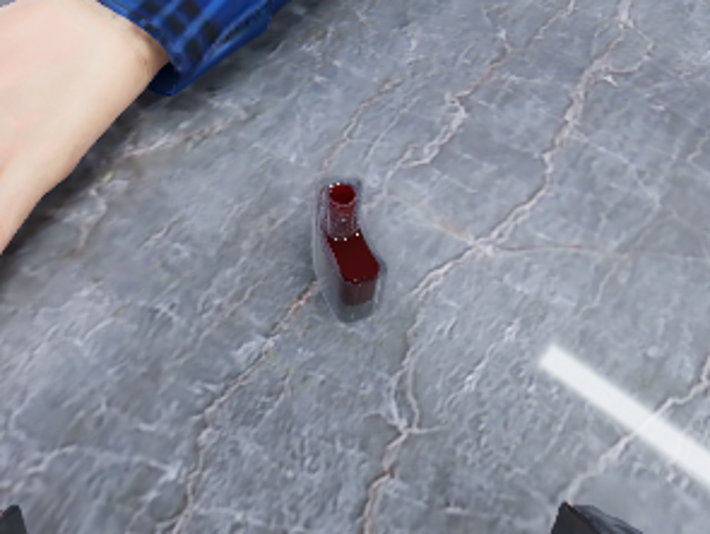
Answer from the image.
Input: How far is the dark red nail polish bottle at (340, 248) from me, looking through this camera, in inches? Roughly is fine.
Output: 9 in
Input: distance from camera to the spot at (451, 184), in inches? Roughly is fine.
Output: 11 in
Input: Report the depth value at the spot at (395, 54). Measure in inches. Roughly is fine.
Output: 12 in
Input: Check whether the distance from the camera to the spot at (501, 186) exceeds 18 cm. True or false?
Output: True
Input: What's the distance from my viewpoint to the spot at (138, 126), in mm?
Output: 285 mm
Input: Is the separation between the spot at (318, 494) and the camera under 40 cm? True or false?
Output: True
